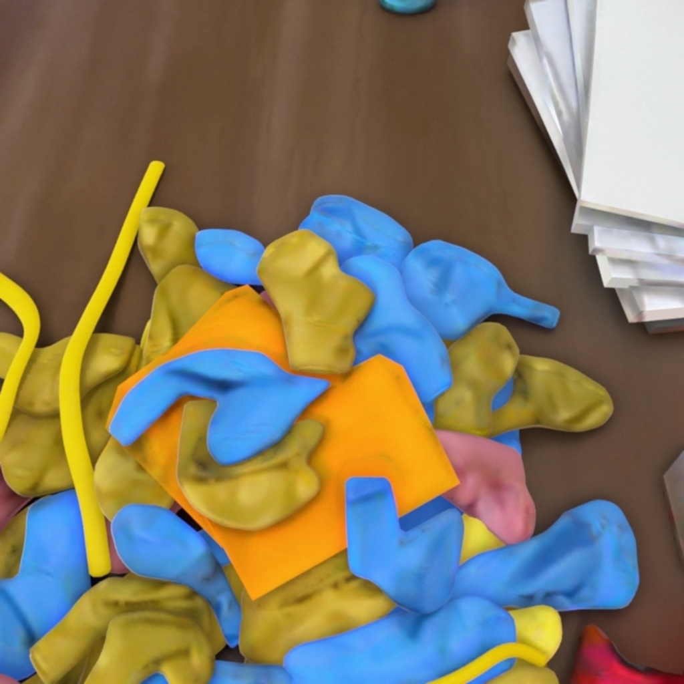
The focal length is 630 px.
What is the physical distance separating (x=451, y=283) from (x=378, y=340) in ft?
0.18

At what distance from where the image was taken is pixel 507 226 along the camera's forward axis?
0.37 meters

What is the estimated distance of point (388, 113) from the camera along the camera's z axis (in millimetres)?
407

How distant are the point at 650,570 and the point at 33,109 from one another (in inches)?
17.38

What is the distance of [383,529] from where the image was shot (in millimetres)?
248

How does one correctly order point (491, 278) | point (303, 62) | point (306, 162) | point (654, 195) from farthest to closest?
1. point (303, 62)
2. point (306, 162)
3. point (491, 278)
4. point (654, 195)

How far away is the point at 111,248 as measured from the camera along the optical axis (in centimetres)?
36.3

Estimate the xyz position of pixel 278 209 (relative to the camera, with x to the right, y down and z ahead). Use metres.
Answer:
(-0.037, -0.079, 0.375)

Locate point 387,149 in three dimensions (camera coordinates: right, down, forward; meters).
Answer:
(0.028, -0.120, 0.395)

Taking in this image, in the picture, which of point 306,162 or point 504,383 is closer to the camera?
point 504,383

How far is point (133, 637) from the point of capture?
24.4 cm

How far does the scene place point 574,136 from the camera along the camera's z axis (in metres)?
0.35

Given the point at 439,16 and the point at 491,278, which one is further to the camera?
the point at 439,16

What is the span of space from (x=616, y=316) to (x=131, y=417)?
25.5cm

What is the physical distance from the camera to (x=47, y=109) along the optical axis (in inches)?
16.08

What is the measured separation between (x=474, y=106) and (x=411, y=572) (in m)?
0.30

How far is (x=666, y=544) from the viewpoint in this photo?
29.4 centimetres
